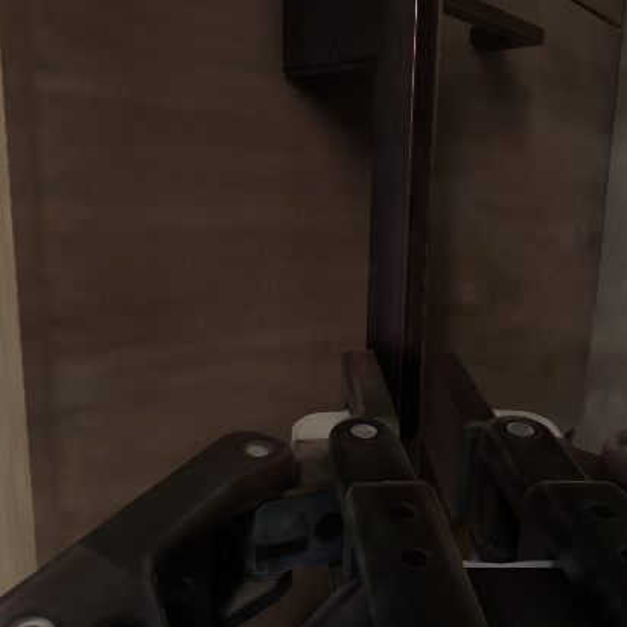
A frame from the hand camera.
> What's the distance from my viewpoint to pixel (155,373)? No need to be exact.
15 cm
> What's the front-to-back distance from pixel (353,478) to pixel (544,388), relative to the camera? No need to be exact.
57 cm
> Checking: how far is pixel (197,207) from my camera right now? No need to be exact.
16 cm
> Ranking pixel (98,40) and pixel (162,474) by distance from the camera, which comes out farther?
pixel (162,474)
